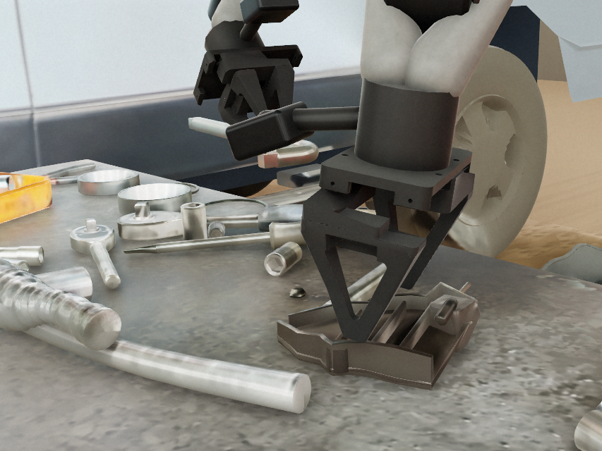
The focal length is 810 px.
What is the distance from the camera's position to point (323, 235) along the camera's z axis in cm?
43.8

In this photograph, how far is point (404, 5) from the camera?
45.6 centimetres

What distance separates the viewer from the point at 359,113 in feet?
1.538

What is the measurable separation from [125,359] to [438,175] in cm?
22.2

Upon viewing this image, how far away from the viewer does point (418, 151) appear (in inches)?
17.68

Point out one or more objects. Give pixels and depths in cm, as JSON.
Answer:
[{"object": "metal bearing ring", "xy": [106, 179], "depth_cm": 103.9}, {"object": "short silver socket", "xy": [290, 249], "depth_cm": 68.9}]

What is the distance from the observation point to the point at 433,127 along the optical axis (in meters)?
0.447

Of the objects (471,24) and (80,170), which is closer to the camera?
(471,24)

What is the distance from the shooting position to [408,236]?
435 mm

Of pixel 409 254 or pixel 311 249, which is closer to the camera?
pixel 409 254

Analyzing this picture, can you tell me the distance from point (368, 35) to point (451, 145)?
7.9cm

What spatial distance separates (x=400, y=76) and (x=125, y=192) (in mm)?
535

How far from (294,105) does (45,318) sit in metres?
0.211

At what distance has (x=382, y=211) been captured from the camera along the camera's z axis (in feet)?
1.787

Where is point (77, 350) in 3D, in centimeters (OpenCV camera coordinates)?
(-14.3, 8.1, 52.4)

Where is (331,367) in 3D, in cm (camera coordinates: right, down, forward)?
(1.9, 8.7, 49.7)

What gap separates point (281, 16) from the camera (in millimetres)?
755

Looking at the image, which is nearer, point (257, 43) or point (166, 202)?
point (257, 43)
